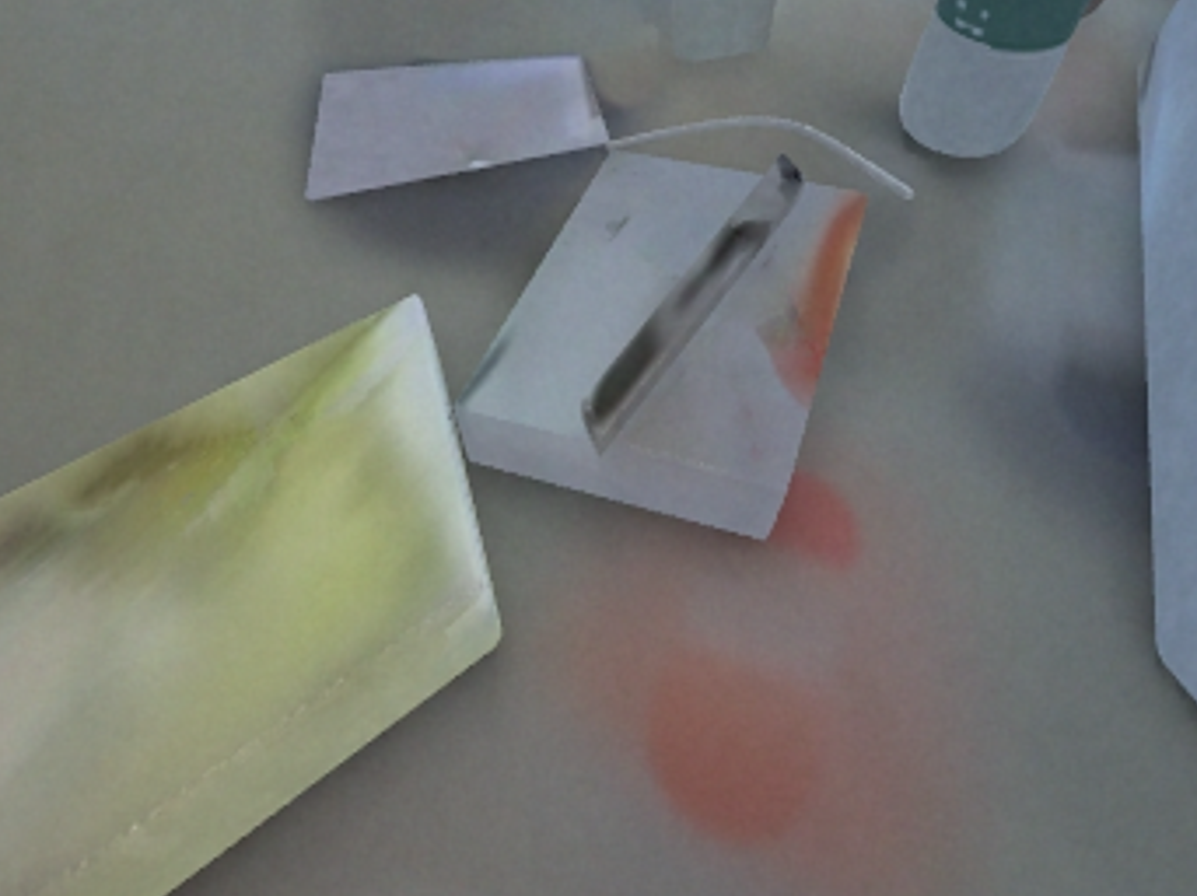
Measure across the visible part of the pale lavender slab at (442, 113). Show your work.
Actual size ≈ 15.2 cm
Edge pixels: (315, 138), (590, 86)
Apparent size = √((590 - 315)² + (138 - 86)²) = 280 px
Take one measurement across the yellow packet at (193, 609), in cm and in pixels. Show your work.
Actual size ≈ 11.7 cm
Edge pixels: (112, 443), (287, 800)
Apparent size = √((287 - 112)² + (800 - 443)²) = 398 px
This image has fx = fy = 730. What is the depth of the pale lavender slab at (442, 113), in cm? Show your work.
Depth = focal length × actual size / apparent size = 730 × 15.2 / 280 = 39.6 cm
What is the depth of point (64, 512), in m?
0.21
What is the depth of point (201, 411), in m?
0.23
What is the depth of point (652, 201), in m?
0.30
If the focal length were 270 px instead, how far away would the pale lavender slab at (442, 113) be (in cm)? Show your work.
Depth = focal length × actual size / apparent size = 270 × 15.2 / 280 = 14.7 cm
